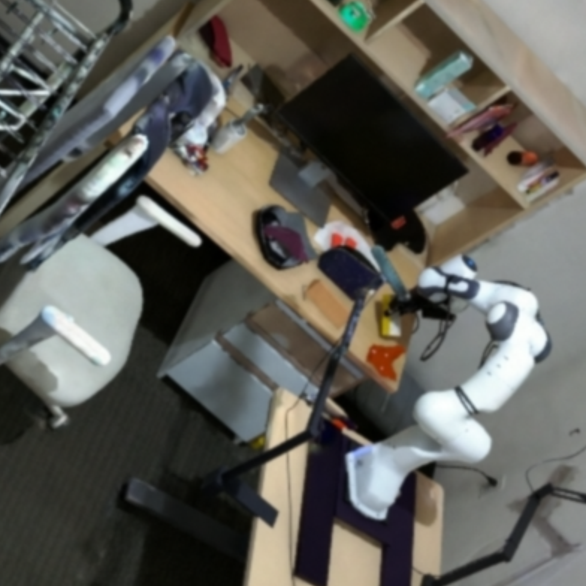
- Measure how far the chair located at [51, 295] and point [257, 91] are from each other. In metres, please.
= 1.06
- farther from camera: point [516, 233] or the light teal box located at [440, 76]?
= point [516, 233]
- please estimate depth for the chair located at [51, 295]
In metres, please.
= 3.91
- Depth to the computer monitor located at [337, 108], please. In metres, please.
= 4.17
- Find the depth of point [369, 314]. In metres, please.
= 4.42
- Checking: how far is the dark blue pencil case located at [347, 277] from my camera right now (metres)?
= 4.32
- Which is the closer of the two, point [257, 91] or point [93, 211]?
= point [93, 211]
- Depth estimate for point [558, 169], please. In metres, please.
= 4.44
